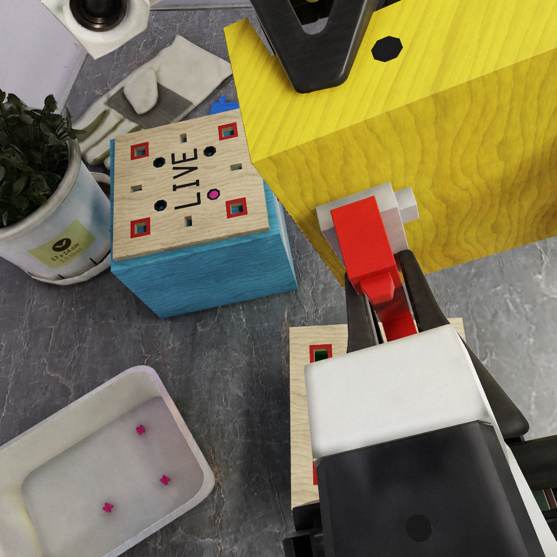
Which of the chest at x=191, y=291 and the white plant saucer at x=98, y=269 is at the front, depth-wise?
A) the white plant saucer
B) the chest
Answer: B) the chest
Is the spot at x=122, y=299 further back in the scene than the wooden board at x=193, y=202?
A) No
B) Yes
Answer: B) Yes
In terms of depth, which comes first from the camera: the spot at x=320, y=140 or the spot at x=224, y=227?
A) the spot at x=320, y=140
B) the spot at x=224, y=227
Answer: A) the spot at x=320, y=140
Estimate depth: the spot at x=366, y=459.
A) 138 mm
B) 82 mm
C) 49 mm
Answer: B) 82 mm
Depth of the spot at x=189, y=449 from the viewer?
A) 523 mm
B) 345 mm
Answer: A) 523 mm
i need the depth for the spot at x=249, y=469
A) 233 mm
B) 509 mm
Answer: B) 509 mm
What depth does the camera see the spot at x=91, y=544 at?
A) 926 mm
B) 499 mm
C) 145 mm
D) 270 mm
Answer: B) 499 mm
